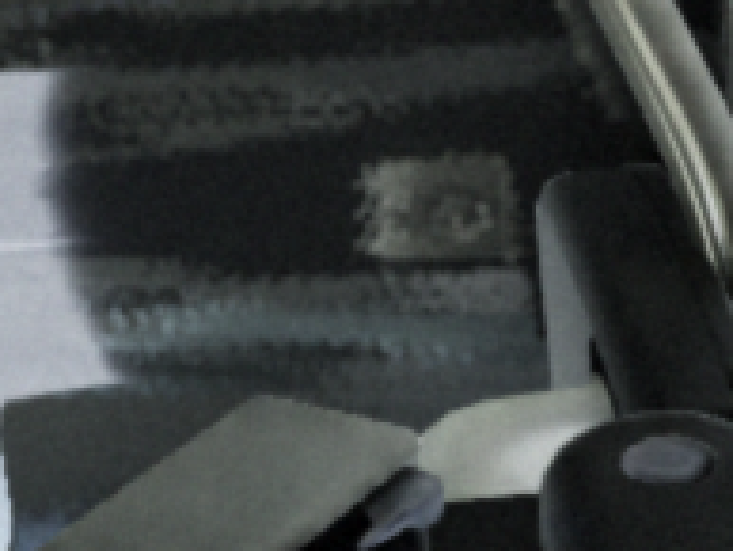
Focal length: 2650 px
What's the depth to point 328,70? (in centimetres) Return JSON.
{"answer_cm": 17.5}
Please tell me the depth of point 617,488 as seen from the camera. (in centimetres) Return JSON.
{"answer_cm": 12.4}
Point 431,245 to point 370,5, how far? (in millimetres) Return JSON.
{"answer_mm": 16}
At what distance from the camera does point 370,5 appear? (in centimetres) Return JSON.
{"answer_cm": 17.4}
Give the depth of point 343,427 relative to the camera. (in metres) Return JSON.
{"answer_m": 0.121}
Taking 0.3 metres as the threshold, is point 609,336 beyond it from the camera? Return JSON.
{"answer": false}
